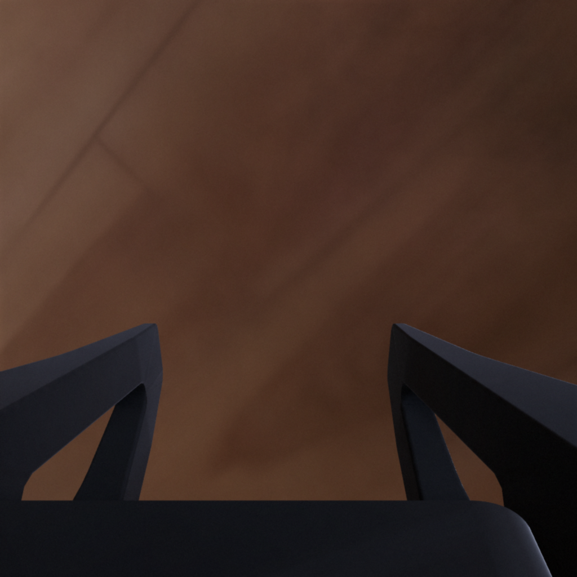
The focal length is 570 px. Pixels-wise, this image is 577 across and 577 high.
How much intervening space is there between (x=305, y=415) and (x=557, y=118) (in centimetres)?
24.6

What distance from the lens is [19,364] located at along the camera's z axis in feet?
1.457

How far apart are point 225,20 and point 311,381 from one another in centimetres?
23.3

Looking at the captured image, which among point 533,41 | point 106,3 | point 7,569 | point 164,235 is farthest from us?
point 164,235

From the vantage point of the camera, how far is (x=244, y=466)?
0.435 metres

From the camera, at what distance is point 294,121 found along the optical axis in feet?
1.093

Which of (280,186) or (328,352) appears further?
(328,352)

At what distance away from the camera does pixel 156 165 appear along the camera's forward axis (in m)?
0.361

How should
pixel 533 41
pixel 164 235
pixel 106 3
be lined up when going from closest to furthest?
pixel 533 41, pixel 106 3, pixel 164 235

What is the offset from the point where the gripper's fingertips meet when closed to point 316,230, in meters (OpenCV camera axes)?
(0.021, -0.049, 0.229)

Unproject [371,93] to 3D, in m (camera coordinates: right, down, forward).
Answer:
(0.046, -0.109, 0.319)

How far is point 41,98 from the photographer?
0.360m

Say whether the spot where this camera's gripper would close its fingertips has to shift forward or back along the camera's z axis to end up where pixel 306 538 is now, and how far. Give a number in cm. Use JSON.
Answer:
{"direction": "back", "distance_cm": 8.4}

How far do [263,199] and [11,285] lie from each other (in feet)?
0.673

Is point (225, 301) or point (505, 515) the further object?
point (225, 301)

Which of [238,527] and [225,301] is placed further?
[225,301]

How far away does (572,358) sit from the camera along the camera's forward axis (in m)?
0.351

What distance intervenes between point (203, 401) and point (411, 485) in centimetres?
32.9

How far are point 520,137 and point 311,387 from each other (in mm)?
206

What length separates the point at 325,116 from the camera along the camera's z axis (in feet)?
1.078

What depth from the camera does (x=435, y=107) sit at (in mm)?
315

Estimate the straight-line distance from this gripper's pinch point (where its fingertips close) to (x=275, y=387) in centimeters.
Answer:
28.3

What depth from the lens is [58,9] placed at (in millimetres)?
338

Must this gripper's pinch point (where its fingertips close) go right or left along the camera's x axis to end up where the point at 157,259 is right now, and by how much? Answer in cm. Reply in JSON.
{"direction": "left", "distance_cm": 8.5}

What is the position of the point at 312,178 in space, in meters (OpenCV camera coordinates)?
(0.014, -0.066, 0.343)

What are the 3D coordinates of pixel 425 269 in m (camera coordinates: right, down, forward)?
(0.084, -0.012, 0.349)

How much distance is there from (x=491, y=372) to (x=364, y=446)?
34.4 centimetres
